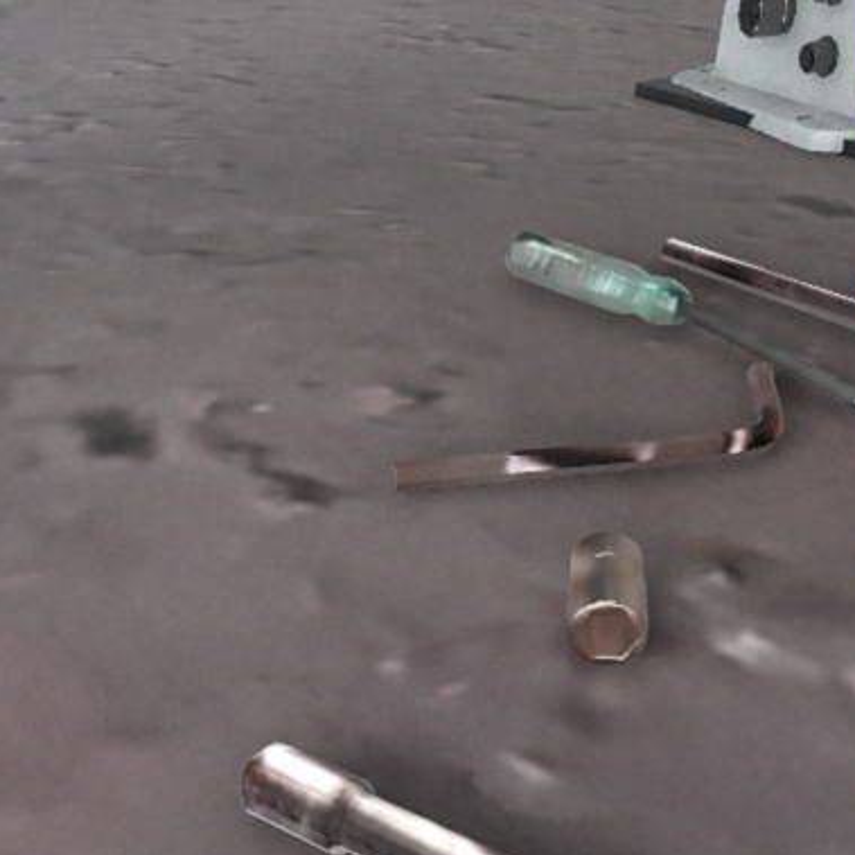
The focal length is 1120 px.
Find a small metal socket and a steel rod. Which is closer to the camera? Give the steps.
Small metal socket: at (603, 598), depth ≈ 20.0 cm
Steel rod: at (285, 797), depth ≈ 16.7 cm
Comparison: 16.7 < 20.0
Closer: steel rod
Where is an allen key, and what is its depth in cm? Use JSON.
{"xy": [443, 468], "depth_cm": 26.0}
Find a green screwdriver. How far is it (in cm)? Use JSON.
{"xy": [531, 258], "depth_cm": 36.4}
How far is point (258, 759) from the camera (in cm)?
17.1
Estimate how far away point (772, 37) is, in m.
0.56
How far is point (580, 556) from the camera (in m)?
0.22
